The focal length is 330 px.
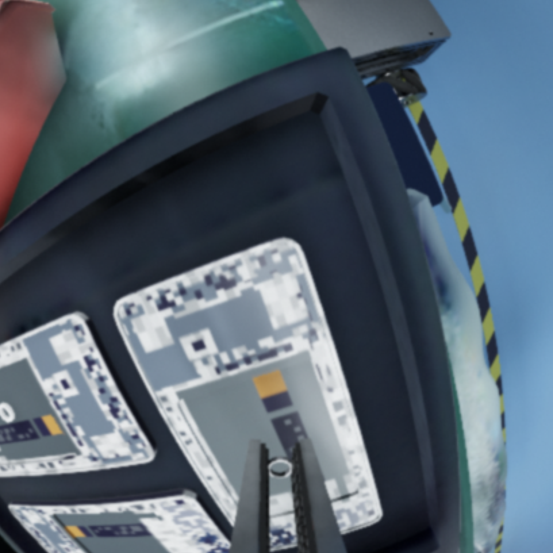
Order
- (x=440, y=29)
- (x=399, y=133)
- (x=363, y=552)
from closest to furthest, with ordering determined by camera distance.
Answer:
(x=363, y=552) → (x=399, y=133) → (x=440, y=29)

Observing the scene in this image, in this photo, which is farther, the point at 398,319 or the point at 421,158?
the point at 421,158

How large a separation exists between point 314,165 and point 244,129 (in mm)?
30

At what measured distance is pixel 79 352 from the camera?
4.88 inches

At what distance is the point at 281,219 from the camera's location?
0.124m

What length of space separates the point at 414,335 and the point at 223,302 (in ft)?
0.236

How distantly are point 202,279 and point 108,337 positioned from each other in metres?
0.052

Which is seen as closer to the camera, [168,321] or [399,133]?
[168,321]

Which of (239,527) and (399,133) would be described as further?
(399,133)

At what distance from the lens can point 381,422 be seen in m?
0.140

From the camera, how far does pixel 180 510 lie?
140mm

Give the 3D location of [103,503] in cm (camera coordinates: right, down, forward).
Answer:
(-9.7, 12.9, 13.8)

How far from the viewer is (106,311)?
12.7 centimetres

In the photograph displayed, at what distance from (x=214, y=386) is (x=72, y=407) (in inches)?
2.93

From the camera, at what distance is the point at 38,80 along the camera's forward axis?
11.1 cm

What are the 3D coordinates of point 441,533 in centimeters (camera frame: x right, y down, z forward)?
(9.9, 15.0, 13.5)

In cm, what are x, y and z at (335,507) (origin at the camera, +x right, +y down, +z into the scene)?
(3.2, 12.2, 14.3)

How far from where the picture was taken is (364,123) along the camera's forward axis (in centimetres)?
10.0

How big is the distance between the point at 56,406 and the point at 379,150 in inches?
7.06

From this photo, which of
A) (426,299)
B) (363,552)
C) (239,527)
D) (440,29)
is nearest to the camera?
(239,527)

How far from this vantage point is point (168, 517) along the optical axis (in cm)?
14.1

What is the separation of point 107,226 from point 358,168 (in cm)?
9.9

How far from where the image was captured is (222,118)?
9.8cm
